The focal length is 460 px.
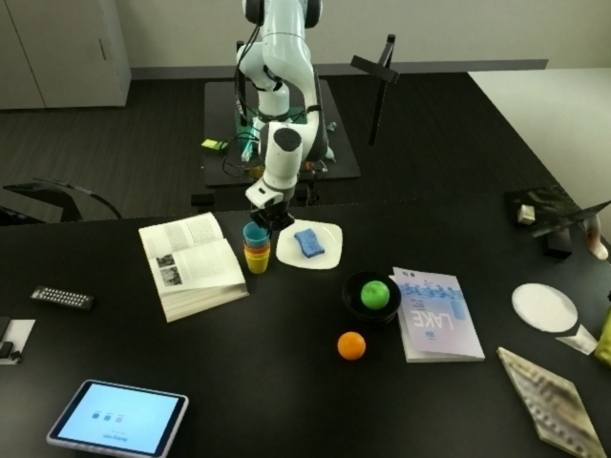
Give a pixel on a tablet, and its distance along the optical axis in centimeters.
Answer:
(146,427), 105.1 centimeters

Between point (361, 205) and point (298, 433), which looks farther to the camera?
point (361, 205)

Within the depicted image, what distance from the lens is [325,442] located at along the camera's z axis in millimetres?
1107

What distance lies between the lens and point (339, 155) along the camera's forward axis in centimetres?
187.8

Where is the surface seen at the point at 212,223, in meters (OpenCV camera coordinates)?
(-0.303, -0.017, 1.514)

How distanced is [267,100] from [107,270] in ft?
2.606

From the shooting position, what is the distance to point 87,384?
1.136m

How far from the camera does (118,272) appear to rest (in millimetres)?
1429

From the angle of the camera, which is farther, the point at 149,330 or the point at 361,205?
the point at 361,205

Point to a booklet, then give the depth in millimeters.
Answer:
(426, 309), 1351 millimeters

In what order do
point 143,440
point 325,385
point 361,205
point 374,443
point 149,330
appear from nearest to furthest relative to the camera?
point 143,440 → point 374,443 → point 325,385 → point 149,330 → point 361,205

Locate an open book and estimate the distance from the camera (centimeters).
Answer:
(179,269), 135.3 centimeters

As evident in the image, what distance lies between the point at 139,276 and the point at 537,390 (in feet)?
3.820

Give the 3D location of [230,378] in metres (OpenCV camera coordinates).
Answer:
(-0.195, 0.388, 1.207)

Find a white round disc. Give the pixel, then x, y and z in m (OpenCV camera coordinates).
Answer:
(540, 300), at (0.727, 0.220, 1.435)

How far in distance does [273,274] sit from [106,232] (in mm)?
583

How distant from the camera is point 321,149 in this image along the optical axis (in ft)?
3.950

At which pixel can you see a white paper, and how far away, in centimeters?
[17, 335], 125.8 centimeters

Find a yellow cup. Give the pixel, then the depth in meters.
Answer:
(253, 263), 1.407 meters

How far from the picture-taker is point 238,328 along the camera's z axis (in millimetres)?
1312

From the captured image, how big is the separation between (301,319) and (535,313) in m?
0.705

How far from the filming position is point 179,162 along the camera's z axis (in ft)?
9.824

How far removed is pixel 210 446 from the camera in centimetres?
108.6
